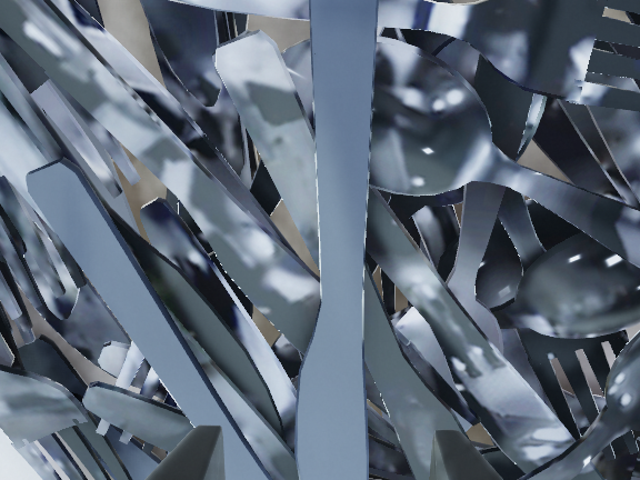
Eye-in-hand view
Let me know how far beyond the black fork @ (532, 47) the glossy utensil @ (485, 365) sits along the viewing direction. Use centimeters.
3.7 centimetres

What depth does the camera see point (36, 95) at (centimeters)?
24.6 centimetres

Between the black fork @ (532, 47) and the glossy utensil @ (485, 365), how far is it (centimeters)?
8.2 centimetres

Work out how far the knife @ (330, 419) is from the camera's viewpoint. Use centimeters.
24.7 centimetres

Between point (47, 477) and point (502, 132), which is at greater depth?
Point (47, 477)

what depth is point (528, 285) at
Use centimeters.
24.8 centimetres

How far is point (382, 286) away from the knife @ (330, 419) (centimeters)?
4.4 centimetres

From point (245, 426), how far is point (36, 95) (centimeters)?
9.7 centimetres

